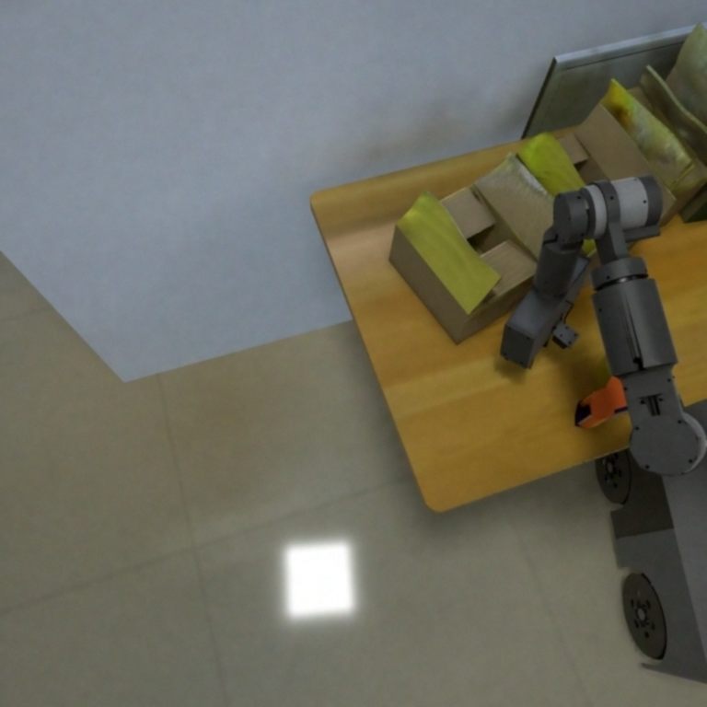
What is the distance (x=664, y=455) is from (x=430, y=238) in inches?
17.08

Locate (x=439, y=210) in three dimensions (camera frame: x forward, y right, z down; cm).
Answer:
(83.3, 12.7, -21.1)

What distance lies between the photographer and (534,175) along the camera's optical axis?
876mm

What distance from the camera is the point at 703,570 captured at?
114.2cm

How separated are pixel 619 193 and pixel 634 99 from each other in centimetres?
35.8

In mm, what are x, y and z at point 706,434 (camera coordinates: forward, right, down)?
(613, 382, 87)

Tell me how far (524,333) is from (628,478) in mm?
824

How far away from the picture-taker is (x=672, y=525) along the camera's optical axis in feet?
3.860

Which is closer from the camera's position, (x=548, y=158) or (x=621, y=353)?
(x=621, y=353)

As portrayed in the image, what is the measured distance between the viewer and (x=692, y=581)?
113.3 cm

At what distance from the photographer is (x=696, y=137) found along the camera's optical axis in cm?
89.5

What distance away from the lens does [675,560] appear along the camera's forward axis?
3.838 ft

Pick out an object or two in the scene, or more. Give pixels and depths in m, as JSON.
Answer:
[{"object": "open brown box", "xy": [490, 260], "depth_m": 0.875}]

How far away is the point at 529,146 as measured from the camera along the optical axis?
0.884 meters

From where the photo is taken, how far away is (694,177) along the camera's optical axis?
0.893 metres

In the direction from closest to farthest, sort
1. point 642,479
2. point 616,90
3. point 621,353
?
point 621,353, point 616,90, point 642,479

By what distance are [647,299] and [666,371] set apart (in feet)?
0.252

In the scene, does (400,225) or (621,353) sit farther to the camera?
(400,225)
